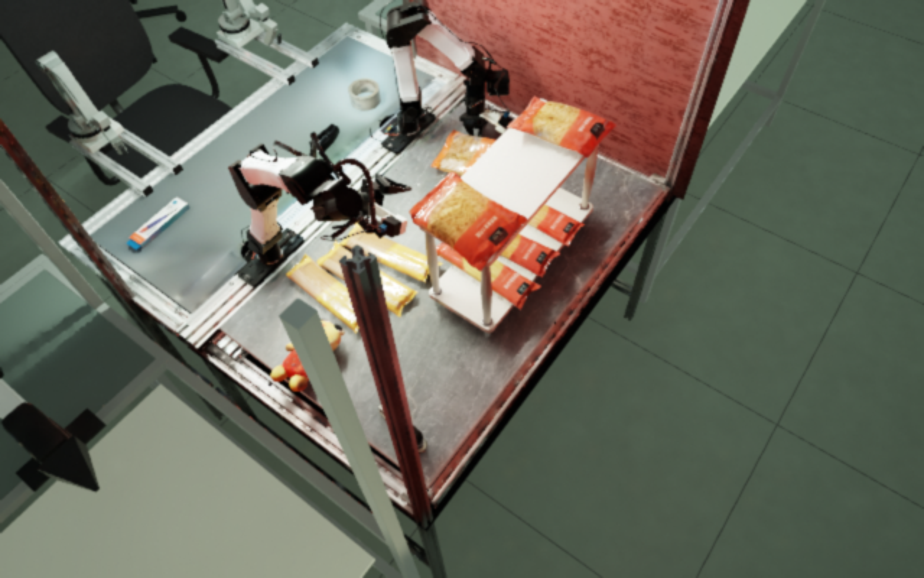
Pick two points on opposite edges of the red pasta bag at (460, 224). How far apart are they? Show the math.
True size ≈ 14.1 cm
Opposite edges: (446, 244), (483, 194)
Size in pixels = √((483 − 446)² + (244 − 194)²) = 62 px
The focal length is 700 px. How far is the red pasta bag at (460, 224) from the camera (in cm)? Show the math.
Distance = focal length × true size ÷ size in pixels = 700 × 14.1 ÷ 62 = 159.2 cm
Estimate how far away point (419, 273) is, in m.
1.856
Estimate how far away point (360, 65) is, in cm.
239.5
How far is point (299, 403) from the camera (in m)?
1.750
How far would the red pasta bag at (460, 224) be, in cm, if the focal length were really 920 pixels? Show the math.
Distance = focal length × true size ÷ size in pixels = 920 × 14.1 ÷ 62 = 209.2 cm
